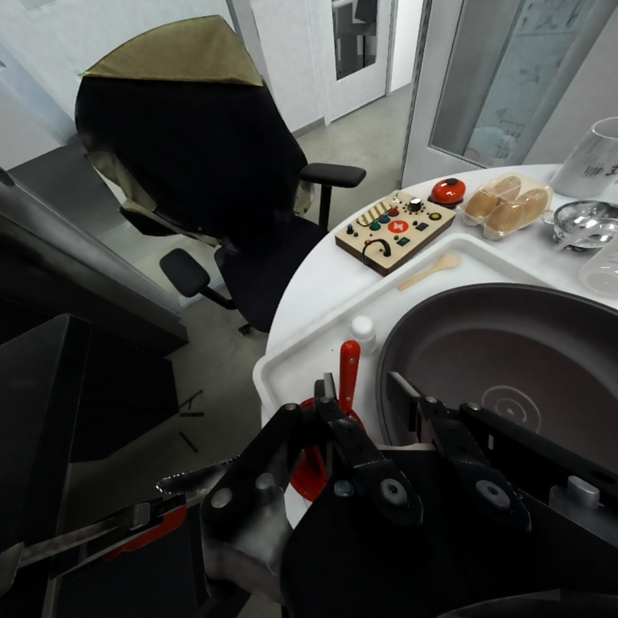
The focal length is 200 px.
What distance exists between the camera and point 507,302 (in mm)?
283

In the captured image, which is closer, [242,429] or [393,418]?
[393,418]

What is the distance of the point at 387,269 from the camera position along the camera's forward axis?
37.1 centimetres

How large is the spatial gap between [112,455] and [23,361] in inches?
53.60

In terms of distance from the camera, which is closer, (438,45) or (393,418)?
(393,418)

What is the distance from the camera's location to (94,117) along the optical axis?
54.0cm

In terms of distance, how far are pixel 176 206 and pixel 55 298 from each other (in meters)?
0.618

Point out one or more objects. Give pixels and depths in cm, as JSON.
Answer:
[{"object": "wooden spoon", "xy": [442, 263], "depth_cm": 37.3}, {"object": "red handled utensil", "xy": [352, 361], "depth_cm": 17.3}, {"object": "clear plastic measuring cup", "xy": [602, 284], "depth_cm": 28.3}, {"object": "office chair", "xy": [228, 153], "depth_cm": 72.5}]

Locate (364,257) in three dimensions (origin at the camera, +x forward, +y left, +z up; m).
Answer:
(0.365, -0.098, 0.091)

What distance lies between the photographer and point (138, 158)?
608mm

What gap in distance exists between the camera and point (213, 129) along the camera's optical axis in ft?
2.226

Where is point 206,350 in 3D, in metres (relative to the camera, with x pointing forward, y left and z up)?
(1.270, 0.638, -0.258)

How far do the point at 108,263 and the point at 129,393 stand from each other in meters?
0.688

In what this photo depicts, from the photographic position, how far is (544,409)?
9.43 inches

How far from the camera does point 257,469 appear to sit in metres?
0.071

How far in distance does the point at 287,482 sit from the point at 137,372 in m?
1.239

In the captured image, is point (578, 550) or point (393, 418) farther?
point (393, 418)

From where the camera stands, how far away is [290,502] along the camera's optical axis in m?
0.253
